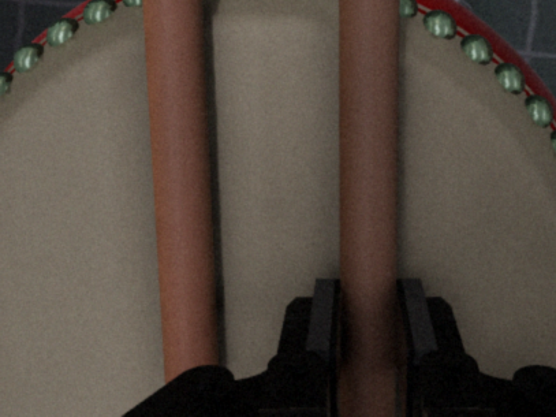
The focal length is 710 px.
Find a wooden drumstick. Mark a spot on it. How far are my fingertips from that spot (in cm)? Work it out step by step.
Where the fingertips would meet: pixel (368, 323), depth ≈ 18.5 cm
Wooden drumstick: pixel (179, 84), depth ≈ 18.1 cm
Forward = object depth − fingertip depth = 18.1 − 18.5 = -0.4 cm
Right of the fingertips ≈ -4.8 cm
Down from the fingertips ≈ -6.2 cm
Straight-line distance = √(forward² + right² + down²) = √((-0.4)² + (-4.8)² + (-6.2)²) = 7.9 cm
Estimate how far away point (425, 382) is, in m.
0.14
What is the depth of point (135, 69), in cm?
19.5
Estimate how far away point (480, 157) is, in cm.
19.6
